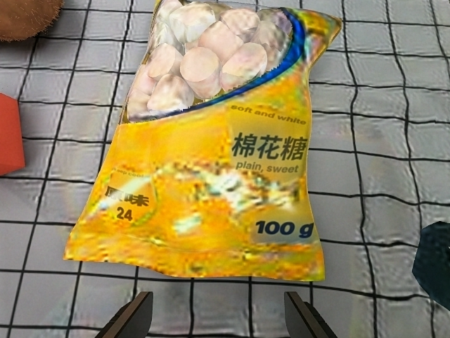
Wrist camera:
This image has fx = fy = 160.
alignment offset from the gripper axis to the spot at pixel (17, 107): Left 0.20 m, up 0.15 m.
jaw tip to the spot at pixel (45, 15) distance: 0.29 m.
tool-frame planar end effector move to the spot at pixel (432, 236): Right 0.18 m, up 0.04 m.
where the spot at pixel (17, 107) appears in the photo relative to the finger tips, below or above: Above.
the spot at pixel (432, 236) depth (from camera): 0.13 m.
